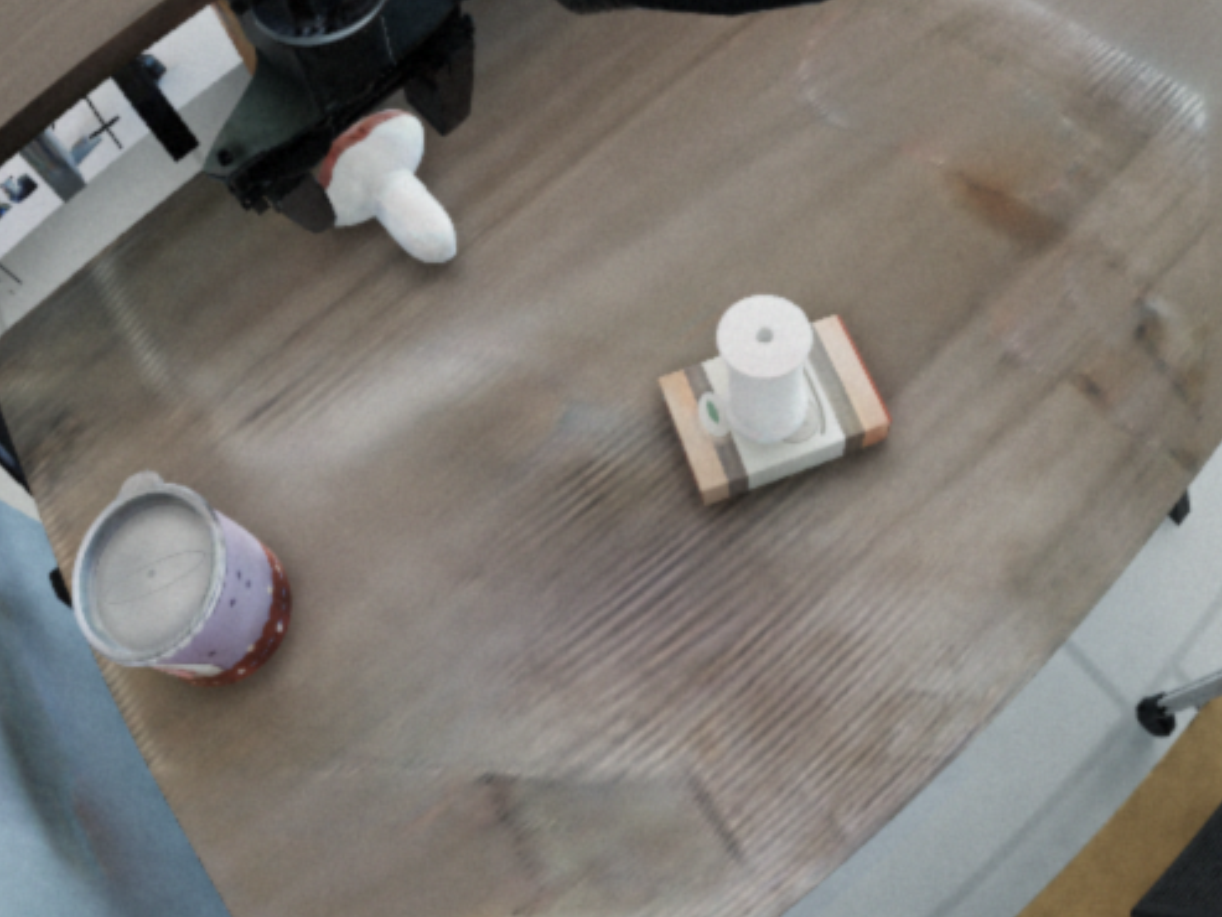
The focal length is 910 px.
1. Width across the white spool, please.
Approx. 2.4 centimeters.
2. Camera distance of the white spool?
Approx. 27.4 centimeters.
